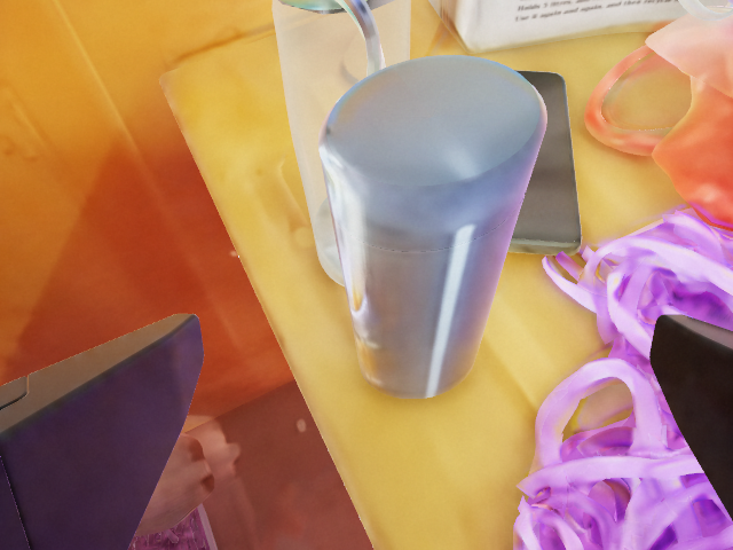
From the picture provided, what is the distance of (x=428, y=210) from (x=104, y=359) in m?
0.098

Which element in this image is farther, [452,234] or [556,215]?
[556,215]

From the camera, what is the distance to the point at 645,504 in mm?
243

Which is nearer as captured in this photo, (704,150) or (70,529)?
(70,529)

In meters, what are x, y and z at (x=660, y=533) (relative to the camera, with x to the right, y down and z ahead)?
(0.123, 0.108, 0.239)

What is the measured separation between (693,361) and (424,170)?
0.083 m

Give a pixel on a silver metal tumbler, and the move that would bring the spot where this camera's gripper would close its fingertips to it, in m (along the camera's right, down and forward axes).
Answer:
(414,348), offset (0.010, 0.019, 0.138)

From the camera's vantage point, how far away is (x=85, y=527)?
76 mm

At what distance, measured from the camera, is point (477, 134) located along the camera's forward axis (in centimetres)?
15.7

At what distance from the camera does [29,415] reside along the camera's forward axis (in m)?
0.066

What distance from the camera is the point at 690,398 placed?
0.095 metres

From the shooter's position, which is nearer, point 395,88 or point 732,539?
point 395,88

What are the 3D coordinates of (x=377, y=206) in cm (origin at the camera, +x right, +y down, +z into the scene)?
(0.3, -1.9, 16.0)

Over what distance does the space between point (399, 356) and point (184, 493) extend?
671mm

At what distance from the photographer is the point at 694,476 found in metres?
0.245

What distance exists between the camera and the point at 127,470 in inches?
3.34

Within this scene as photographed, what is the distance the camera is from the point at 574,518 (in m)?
0.253

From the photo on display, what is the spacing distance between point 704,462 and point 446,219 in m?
0.091
